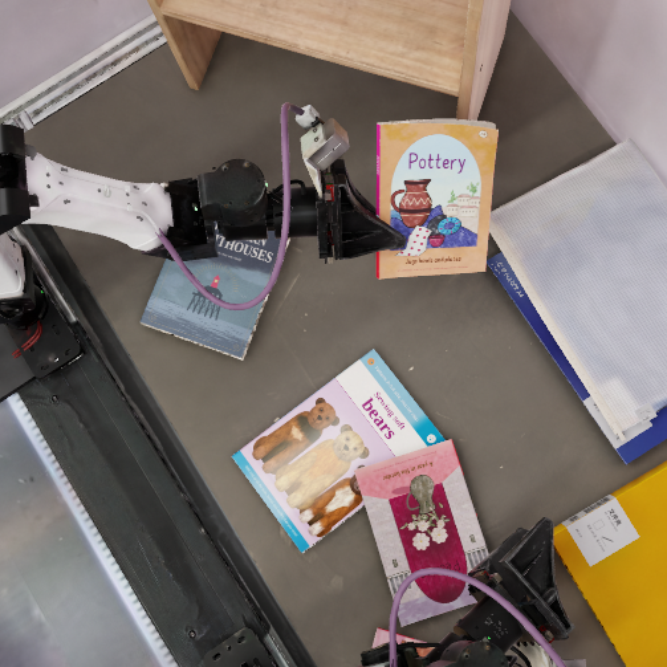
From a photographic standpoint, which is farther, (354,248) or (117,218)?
(354,248)

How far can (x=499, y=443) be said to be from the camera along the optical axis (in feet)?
3.979

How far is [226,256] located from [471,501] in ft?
1.483

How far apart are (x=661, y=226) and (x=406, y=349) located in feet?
1.221

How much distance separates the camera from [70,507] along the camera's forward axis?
1.237 meters

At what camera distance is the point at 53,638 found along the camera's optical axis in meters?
1.204

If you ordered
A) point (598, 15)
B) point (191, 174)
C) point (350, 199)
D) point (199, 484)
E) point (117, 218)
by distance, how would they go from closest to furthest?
1. point (117, 218)
2. point (350, 199)
3. point (598, 15)
4. point (199, 484)
5. point (191, 174)

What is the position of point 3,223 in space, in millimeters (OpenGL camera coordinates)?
(-306, 102, -888)

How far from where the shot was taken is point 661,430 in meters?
1.187

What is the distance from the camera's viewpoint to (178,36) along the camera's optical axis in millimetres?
1220

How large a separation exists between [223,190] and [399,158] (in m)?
0.201

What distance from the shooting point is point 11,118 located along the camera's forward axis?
1.379 metres

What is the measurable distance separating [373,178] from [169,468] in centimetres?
47.4

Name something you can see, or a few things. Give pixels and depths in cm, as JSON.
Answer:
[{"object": "orange pottery book", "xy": [440, 199], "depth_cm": 108.3}, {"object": "blue binder", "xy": [646, 438], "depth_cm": 118.5}, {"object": "translucent binder", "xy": [629, 296], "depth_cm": 122.5}]

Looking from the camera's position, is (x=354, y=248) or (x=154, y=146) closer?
(x=354, y=248)

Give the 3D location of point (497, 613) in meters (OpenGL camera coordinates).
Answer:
(0.175, -0.298, -1.021)

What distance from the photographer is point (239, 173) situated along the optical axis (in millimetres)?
994

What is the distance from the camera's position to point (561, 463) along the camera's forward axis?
1201mm
